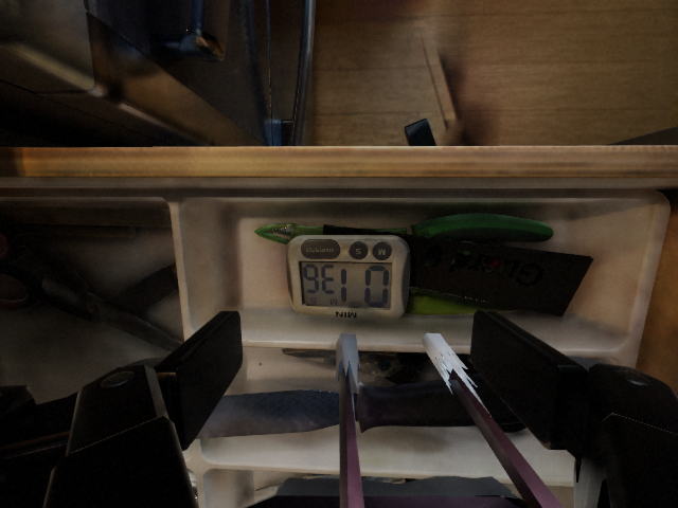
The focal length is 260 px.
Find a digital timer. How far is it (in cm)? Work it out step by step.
Location: (368, 276)
Endpoints: (287, 277), (409, 277)
Span in pixels = 409 - 287 = 122 px
Physical span ~ 8.4 cm
Distance = focal length * physical span / span in pixels = 260 * 8.4 / 122 = 17.9 cm
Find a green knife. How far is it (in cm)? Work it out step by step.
Location: (452, 225)
Endpoints: (411, 229), (551, 229)
Span in pixels = 551 - 411 = 140 px
Physical span ~ 9.5 cm
Distance = focal length * physical span / span in pixels = 260 * 9.5 / 140 = 17.6 cm
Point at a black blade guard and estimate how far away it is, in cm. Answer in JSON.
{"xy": [484, 282], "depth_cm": 18.2}
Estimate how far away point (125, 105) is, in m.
0.15
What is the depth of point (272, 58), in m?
0.42
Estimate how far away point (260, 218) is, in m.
0.20
